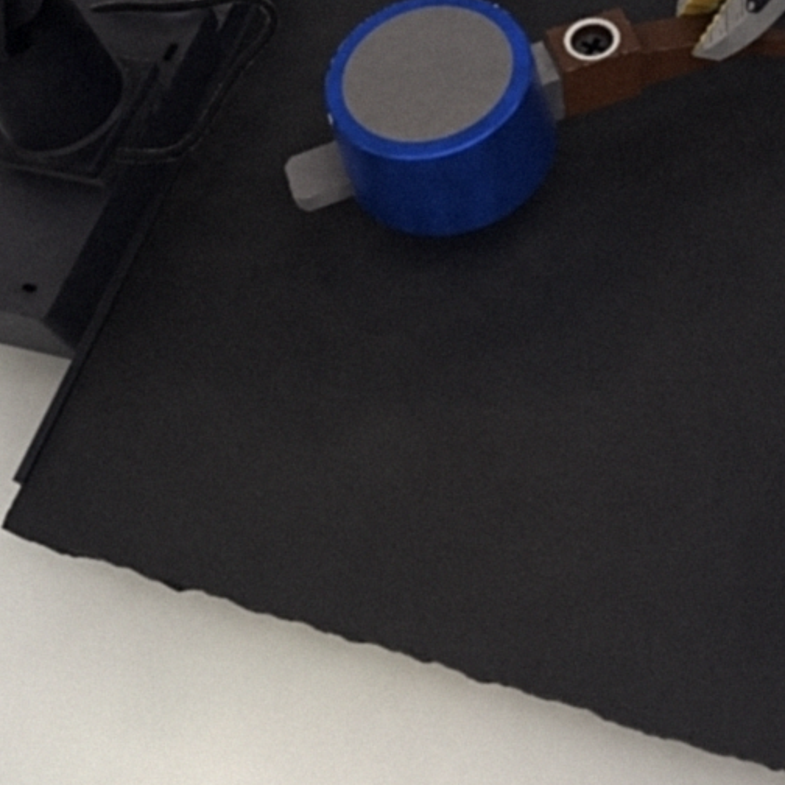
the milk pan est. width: 10.4 cm
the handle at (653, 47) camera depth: 43.4 cm
